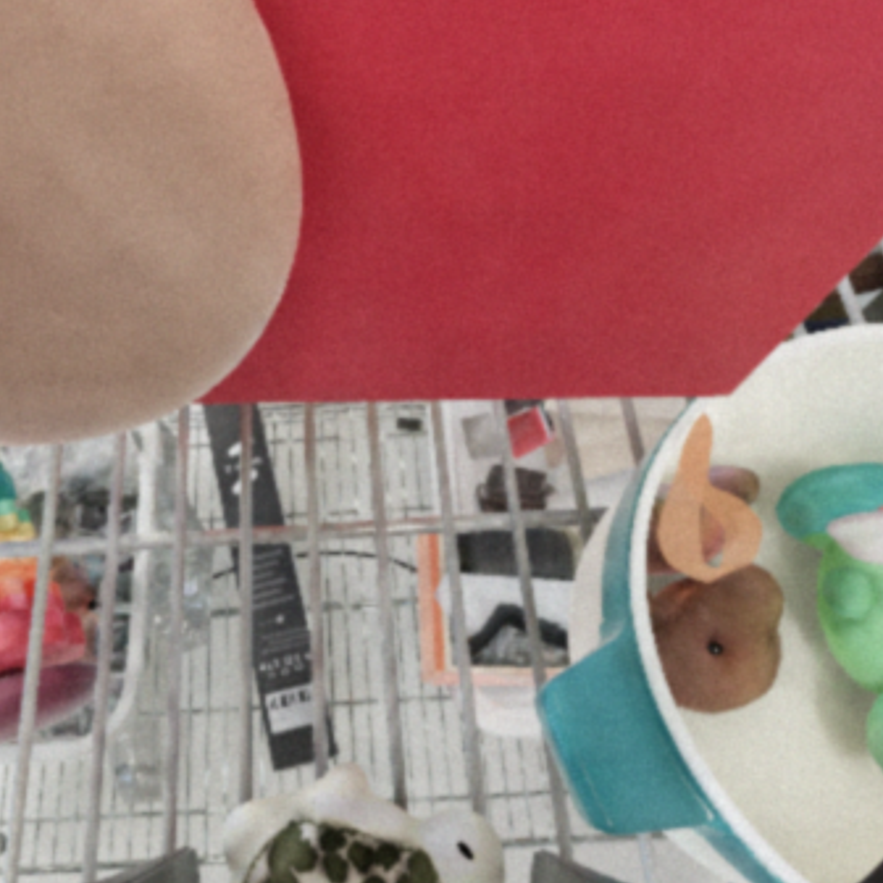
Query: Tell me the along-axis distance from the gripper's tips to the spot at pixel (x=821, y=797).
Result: Something like 2.2 cm.
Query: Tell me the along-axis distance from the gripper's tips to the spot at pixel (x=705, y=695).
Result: Something like 2.3 cm.
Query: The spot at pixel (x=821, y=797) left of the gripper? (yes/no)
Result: No
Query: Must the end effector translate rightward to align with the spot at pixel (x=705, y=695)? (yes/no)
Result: Yes
